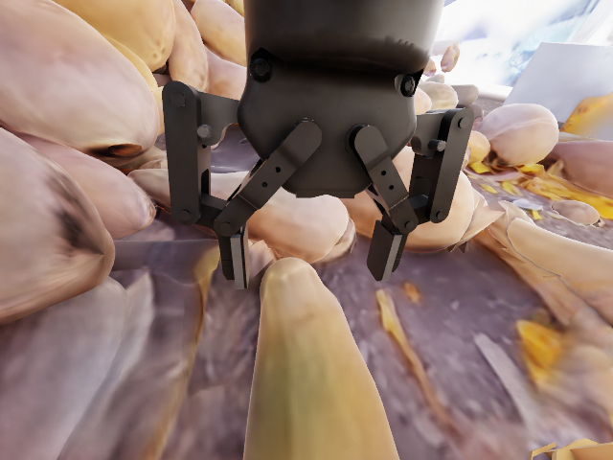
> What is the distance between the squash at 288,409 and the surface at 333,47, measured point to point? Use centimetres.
16.3 centimetres
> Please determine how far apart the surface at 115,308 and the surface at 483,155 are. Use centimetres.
92.5 centimetres
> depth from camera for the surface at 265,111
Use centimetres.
8.9 centimetres
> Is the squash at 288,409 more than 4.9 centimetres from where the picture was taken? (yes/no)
yes
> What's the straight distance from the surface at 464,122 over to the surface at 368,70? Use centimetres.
5.5 centimetres
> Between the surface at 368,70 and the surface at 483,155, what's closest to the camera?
the surface at 368,70
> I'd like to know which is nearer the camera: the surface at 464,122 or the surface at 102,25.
the surface at 464,122
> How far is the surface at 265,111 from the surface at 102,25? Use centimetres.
45.9 centimetres
